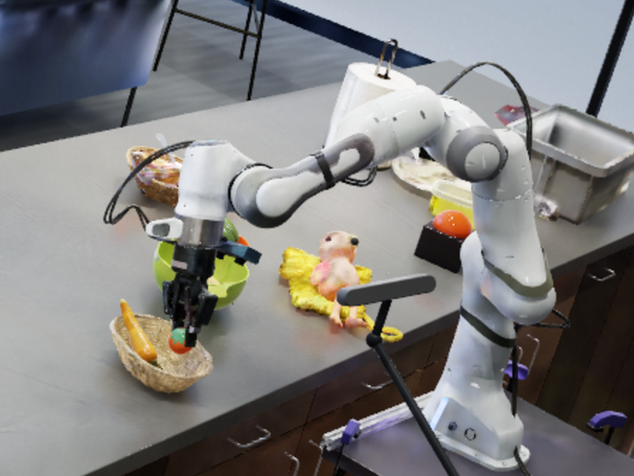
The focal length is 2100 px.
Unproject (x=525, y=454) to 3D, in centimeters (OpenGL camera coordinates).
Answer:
(40.0, -41.3, -403.4)

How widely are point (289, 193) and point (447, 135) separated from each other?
338mm

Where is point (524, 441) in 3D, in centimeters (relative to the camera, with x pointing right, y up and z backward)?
(40.4, -39.6, -410.9)

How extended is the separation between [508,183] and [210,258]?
572 mm

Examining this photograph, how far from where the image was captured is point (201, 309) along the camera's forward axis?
3580mm

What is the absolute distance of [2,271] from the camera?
3935mm

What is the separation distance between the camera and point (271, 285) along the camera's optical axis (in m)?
4.258

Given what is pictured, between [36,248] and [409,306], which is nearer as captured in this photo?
[36,248]

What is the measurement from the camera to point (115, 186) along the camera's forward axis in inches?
177.53

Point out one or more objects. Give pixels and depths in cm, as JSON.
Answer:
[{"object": "black box", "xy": [445, 251], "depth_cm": 462.6}, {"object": "pink plush toy", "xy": [341, 250], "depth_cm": 423.5}, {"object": "carrot", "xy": [136, 340], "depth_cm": 371.3}]

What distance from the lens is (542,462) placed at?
4.042 m

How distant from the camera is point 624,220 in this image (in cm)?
533.6

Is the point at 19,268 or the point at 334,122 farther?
the point at 334,122

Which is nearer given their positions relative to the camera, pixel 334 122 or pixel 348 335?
pixel 348 335

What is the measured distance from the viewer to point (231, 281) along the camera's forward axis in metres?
4.094

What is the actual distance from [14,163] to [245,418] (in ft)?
3.272

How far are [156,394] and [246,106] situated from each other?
5.698ft

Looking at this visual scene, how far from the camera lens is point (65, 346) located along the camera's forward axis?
12.211 ft
